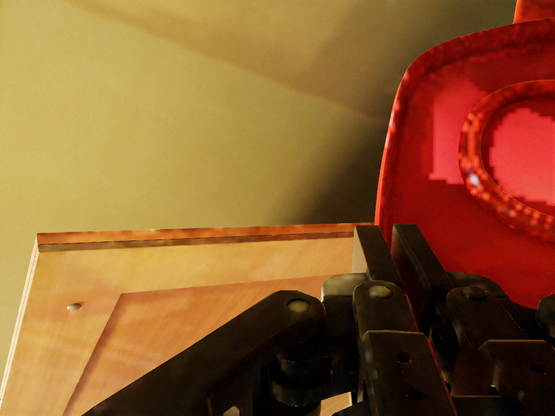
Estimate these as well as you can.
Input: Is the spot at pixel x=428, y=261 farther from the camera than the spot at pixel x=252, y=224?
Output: no
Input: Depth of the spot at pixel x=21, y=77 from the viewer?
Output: 53.5 cm
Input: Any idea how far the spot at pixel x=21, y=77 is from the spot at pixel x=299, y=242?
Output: 32.7 cm
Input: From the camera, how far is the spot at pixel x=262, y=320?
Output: 11.2 cm
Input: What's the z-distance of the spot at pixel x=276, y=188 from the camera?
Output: 62.1 cm
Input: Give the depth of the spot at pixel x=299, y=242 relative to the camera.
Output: 39.7 cm
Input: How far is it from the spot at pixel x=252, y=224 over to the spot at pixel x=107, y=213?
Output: 17.4 cm
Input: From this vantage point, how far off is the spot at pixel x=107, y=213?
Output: 67.5 cm
